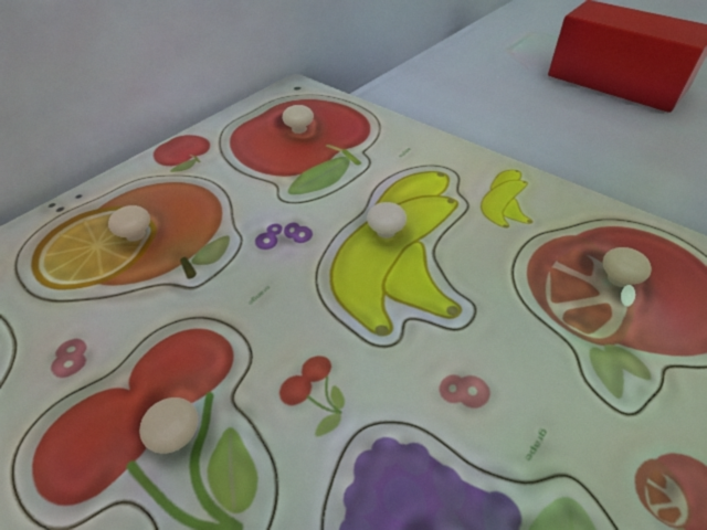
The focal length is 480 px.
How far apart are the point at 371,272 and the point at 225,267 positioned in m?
0.043

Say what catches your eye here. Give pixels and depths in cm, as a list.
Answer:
- beige fruit puzzle board (489, 407): 11.1 cm
- red block (607, 55): 20.9 cm

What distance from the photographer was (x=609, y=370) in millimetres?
117

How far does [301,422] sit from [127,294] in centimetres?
6.4

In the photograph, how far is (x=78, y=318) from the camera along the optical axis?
13.0 cm

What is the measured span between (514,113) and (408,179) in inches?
2.93

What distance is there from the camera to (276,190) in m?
0.166

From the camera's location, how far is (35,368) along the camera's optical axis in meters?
0.120

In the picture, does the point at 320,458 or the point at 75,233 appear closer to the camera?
the point at 320,458

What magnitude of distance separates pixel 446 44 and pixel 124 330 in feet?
0.713

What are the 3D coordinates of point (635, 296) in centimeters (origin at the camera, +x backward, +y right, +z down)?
(-13.2, 7.7, 0.9)

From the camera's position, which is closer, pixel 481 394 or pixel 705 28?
pixel 481 394

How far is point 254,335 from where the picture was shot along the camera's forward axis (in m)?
0.126

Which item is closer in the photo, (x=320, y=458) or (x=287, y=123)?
(x=320, y=458)

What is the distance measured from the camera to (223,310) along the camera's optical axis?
0.431 feet

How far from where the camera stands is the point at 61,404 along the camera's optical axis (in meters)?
0.113

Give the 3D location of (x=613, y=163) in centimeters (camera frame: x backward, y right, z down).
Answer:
(-18.4, 9.9, -3.8)

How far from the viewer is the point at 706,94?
218 mm
